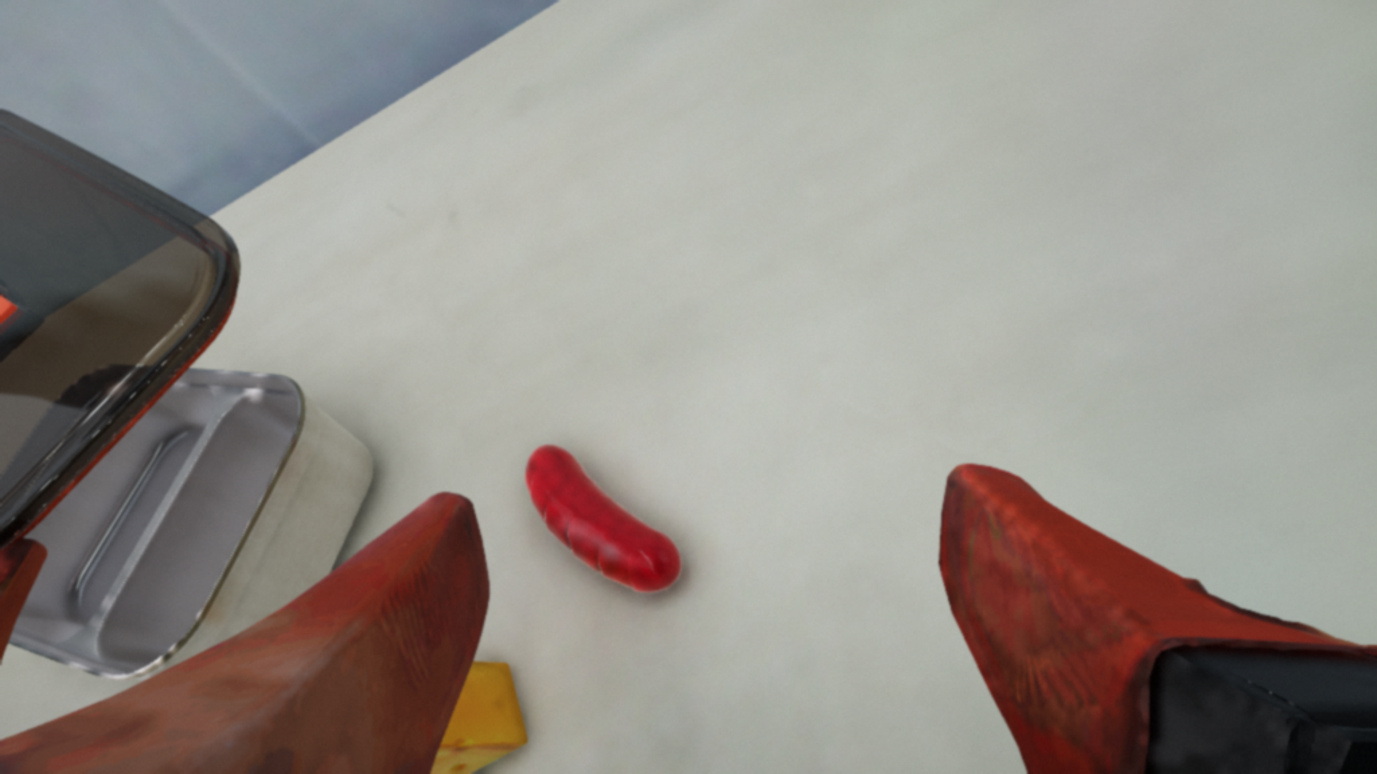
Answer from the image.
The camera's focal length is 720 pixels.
### Teleop here, how wide is the red sausage so I can set the jaws, in centimeters? Digits only.
2.8

### How far away does the red sausage sit from the point where this was shot, in centimeters? Digits only.
29.7

